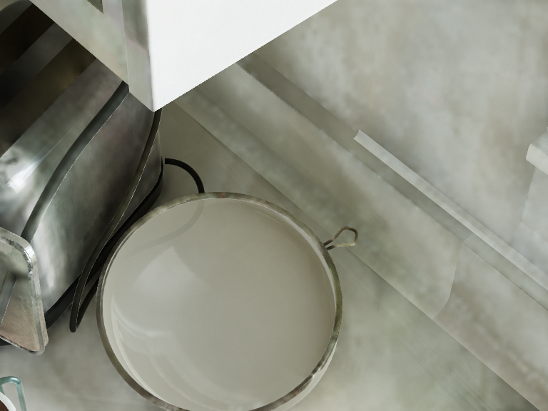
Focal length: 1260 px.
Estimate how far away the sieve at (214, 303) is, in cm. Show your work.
Actual size ≈ 20.3 cm
Edges: (98, 281), (340, 328)
Apparent size = √((340 − 98)² + (328 − 281)²) = 247 px
Distance = focal length × actual size ÷ apparent size = 1260 × 20.3 ÷ 247 = 103.6 cm
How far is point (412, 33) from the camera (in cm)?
96.6
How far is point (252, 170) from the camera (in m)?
1.190
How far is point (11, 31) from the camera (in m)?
1.039
